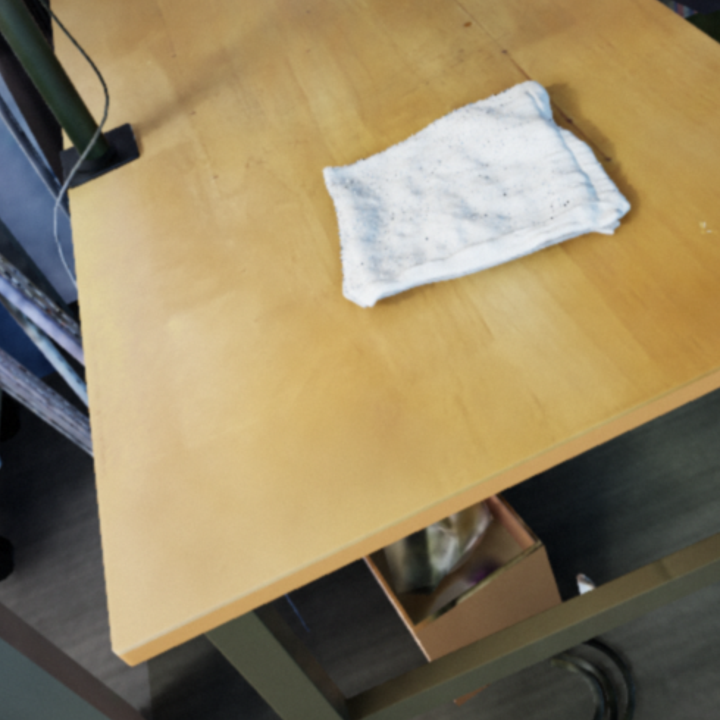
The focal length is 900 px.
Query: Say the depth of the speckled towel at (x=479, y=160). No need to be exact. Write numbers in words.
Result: seventy-four centimetres
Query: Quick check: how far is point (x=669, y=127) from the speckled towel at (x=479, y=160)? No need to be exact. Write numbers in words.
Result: fifteen centimetres
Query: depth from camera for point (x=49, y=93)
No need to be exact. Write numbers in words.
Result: ninety centimetres
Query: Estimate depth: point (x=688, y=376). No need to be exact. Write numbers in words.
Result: fifty-five centimetres
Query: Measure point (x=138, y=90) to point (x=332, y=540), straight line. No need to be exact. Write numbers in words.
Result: seventy centimetres
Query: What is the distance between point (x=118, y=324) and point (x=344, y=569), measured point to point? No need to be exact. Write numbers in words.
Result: ninety-one centimetres
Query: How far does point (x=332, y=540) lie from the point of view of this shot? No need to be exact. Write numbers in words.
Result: fifty-six centimetres
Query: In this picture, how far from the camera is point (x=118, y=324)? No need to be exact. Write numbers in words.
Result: seventy-seven centimetres
